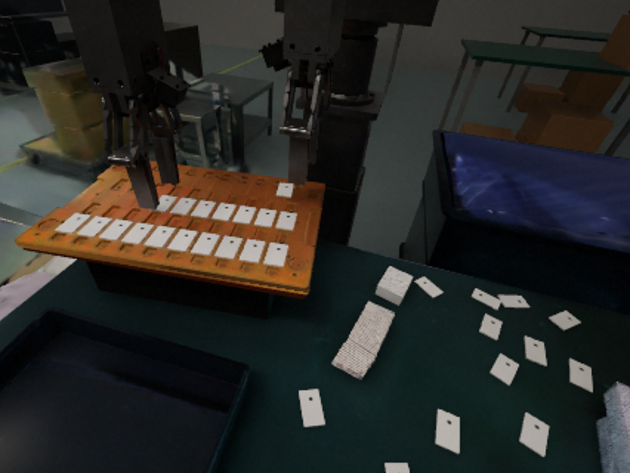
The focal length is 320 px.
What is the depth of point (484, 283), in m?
0.483
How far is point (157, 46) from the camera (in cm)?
31.2
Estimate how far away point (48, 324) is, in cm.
36.2
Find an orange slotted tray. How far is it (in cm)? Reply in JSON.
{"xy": [297, 271], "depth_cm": 33.4}
